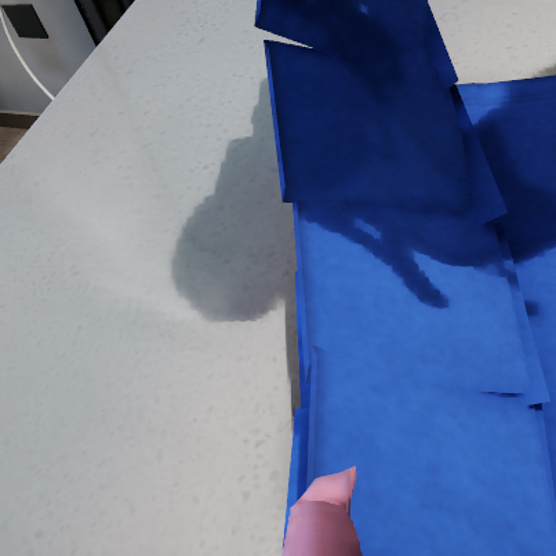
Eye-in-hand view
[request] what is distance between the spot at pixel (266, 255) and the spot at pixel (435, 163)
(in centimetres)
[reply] 9.2
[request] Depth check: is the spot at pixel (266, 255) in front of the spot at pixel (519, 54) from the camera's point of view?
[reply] Yes.
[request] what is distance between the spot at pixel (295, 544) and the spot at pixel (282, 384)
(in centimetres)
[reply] 17.7
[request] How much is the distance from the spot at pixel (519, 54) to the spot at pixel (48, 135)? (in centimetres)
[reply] 28.3
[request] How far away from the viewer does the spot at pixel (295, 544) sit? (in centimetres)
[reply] 10.6
